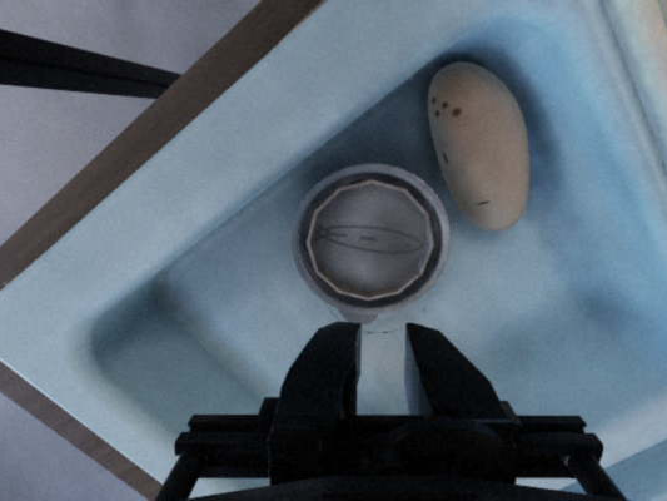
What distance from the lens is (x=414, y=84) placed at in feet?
0.499

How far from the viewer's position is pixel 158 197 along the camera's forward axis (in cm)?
12.0

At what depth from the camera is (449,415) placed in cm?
7.8

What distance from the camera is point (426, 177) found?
0.545 ft

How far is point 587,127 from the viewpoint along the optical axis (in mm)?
113

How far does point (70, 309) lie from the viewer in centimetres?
13.7

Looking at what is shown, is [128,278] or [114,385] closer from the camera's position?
[128,278]

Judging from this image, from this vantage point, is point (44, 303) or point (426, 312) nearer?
point (44, 303)

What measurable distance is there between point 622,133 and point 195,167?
5.33 inches

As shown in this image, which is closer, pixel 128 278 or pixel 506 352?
pixel 128 278

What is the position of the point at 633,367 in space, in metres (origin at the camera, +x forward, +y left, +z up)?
(0.155, -0.140, -0.055)

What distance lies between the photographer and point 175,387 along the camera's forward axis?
17.5 cm

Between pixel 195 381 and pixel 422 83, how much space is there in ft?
0.590

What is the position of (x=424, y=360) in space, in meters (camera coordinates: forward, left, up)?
(0.097, -0.026, -0.031)

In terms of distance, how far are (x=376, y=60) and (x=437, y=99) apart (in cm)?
4.2

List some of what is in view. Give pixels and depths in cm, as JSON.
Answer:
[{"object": "tuna can", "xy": [427, 249], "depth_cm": 14.7}, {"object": "brown potato", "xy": [479, 147], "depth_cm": 12.9}, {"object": "yellow dish rack", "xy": [655, 35], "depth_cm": 8.8}]

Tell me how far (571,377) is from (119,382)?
0.212 m

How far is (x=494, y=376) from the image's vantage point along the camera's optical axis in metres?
0.194
